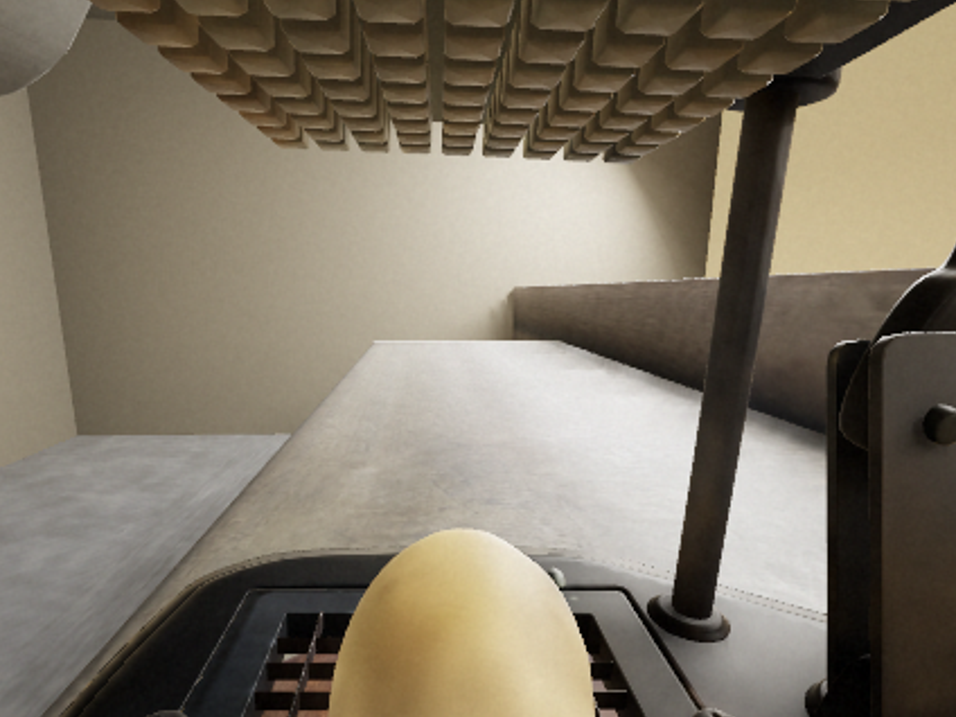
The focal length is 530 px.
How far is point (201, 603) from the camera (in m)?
0.16
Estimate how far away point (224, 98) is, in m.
0.10
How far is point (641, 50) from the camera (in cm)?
6.9
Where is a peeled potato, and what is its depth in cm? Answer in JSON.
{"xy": [445, 715], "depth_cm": 7.3}
